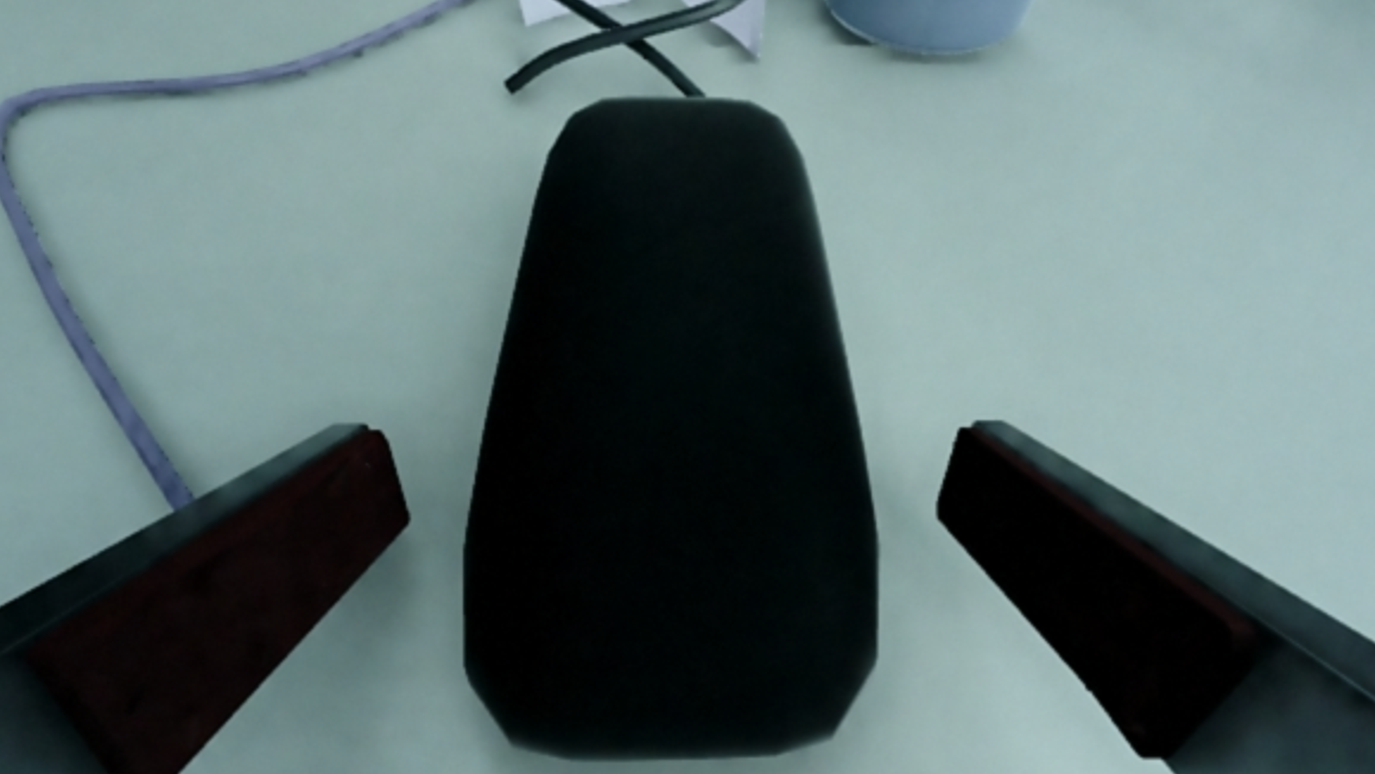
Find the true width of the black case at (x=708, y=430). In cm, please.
Approx. 4.9 cm.
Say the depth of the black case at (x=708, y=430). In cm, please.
Approx. 5.5 cm.
